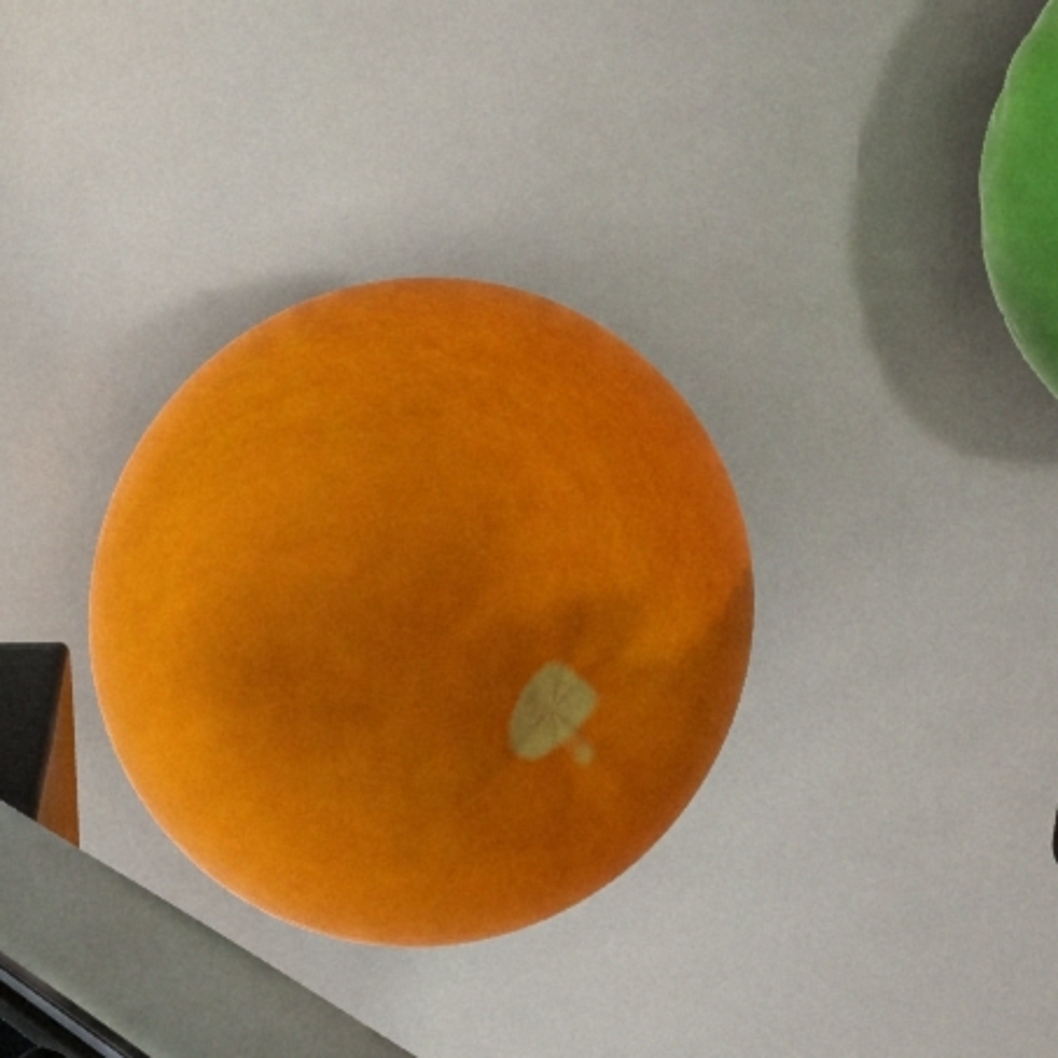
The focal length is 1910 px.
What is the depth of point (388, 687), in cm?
17.6
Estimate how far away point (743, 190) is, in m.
0.25
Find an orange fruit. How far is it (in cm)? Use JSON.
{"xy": [349, 613], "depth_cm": 17.5}
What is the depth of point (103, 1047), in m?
0.09
